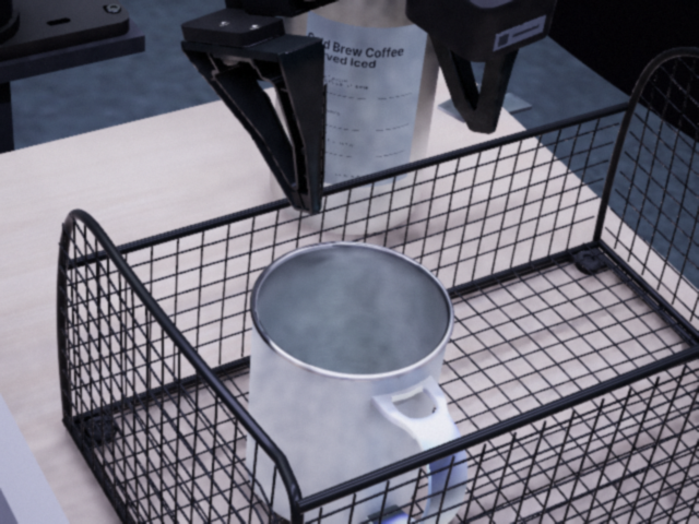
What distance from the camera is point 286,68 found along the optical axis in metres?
0.55

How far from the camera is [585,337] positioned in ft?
2.61

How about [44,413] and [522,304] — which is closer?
[44,413]

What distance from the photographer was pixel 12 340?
754mm

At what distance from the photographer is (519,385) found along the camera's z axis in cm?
76.2

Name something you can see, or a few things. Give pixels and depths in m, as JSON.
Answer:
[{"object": "black wire mesh basket", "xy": [87, 426], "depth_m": 0.704}]

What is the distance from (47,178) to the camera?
2.809ft

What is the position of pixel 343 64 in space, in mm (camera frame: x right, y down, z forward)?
(-3, -101, 770)

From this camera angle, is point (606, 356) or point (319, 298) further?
point (606, 356)

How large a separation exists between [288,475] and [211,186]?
1.316ft

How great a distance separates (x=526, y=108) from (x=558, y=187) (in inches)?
4.51

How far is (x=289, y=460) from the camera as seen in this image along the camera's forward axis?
64.3 cm

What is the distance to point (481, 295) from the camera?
2.624 ft

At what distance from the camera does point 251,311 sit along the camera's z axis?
2.046 ft

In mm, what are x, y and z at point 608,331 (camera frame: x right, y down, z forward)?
(138, 37, 801)

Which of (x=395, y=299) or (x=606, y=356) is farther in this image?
(x=606, y=356)

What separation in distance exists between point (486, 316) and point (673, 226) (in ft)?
3.73

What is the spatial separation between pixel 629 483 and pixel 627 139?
1355 millimetres
